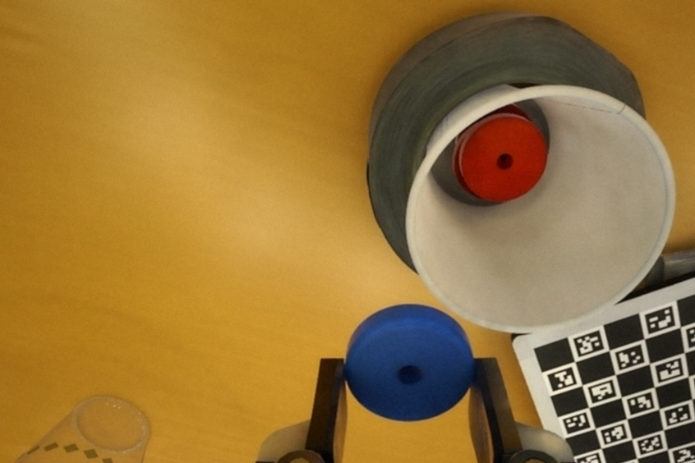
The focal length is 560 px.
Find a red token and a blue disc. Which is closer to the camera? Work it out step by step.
Red token: at (527, 138), depth ≈ 23.6 cm
Blue disc: at (407, 376), depth ≈ 16.4 cm
Compare the depths: 16.4 < 23.6
Answer: blue disc
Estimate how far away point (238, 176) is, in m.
0.294
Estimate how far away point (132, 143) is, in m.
0.286
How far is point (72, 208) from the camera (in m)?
0.302
